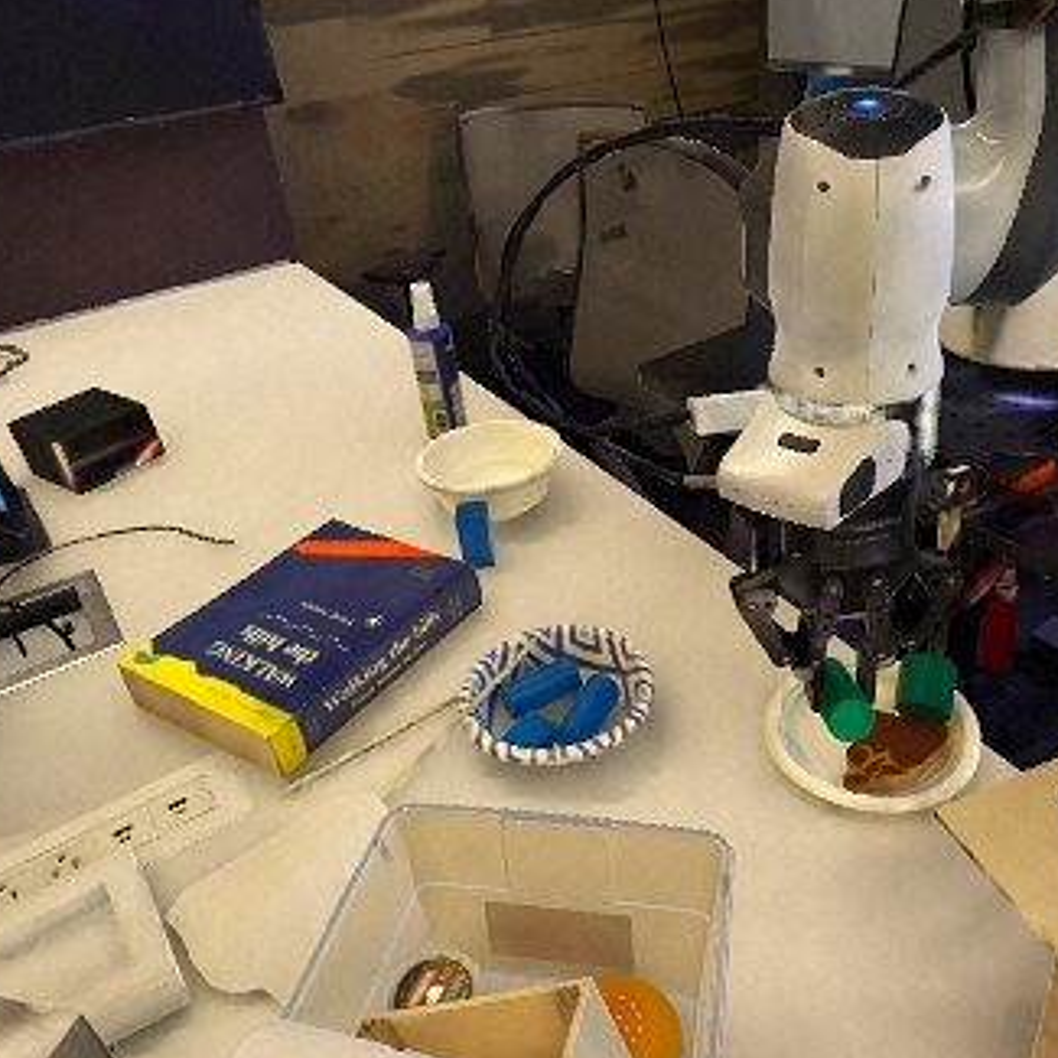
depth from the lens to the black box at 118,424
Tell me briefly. Somewhere near 116.0 centimetres.
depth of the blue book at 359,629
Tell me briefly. Somewhere near 80.2 centimetres.
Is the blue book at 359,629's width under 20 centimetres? no
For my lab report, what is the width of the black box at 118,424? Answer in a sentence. My estimate is 15.5 centimetres.
